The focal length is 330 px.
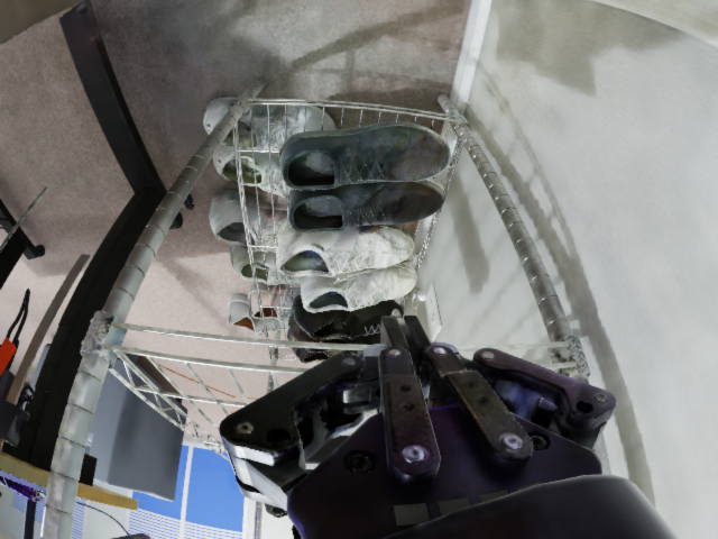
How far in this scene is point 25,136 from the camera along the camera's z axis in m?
0.541

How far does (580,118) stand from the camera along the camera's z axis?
0.253m

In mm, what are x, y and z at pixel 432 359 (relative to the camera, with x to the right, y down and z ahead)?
(27, 34, 118)

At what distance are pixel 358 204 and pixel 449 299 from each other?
0.267 m

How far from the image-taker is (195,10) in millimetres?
435

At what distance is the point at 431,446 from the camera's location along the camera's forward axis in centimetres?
6.9

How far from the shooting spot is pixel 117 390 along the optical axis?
126.4 centimetres

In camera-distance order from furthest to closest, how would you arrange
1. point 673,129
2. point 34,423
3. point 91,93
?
1. point 91,93
2. point 34,423
3. point 673,129

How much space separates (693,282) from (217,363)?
32.2 cm

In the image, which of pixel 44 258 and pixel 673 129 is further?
pixel 44 258

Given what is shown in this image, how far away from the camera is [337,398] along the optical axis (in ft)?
0.377

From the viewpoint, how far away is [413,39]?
20.20 inches

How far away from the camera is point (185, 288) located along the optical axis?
3.509 ft

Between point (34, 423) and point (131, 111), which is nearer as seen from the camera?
point (34, 423)

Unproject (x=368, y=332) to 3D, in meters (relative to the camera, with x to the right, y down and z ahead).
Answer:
(0.024, 0.159, 0.813)

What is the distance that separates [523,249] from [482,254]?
0.625ft

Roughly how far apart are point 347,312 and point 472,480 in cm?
75.0
